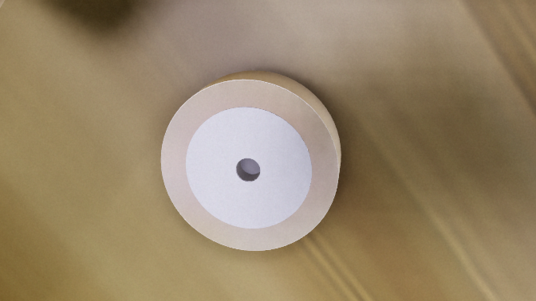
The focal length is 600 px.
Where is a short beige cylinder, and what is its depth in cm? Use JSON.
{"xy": [274, 152], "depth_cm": 25.6}
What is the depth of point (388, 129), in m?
0.271
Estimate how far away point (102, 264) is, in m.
0.315
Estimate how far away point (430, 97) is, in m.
0.264
